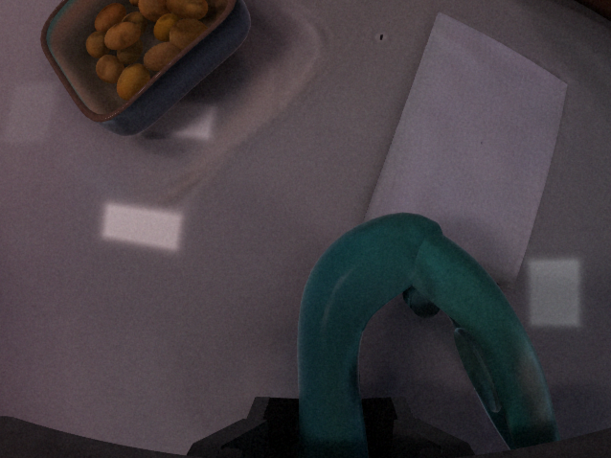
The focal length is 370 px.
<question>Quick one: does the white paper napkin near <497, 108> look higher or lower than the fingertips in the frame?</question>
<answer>higher</answer>
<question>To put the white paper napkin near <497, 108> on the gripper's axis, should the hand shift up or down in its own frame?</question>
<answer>up</answer>
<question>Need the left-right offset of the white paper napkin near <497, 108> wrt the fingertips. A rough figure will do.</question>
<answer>9 centimeters right</answer>
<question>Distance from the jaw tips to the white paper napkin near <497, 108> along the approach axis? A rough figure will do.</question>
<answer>roughly 7 centimeters</answer>
